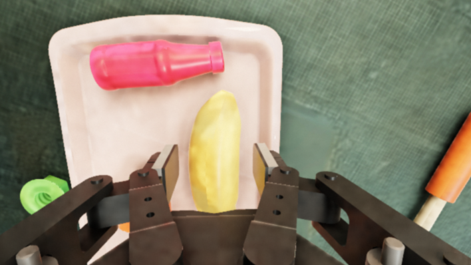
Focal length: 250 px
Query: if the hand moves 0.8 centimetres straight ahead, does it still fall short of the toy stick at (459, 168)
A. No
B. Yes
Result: B
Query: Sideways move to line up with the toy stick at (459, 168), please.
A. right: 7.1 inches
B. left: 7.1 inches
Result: A
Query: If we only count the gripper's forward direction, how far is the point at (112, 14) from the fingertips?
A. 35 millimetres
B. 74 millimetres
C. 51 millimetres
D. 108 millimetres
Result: A
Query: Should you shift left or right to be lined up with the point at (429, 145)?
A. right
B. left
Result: A
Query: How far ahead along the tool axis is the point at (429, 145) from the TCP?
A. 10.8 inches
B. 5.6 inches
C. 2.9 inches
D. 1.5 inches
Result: D
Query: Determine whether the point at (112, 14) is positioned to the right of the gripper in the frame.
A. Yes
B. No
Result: B
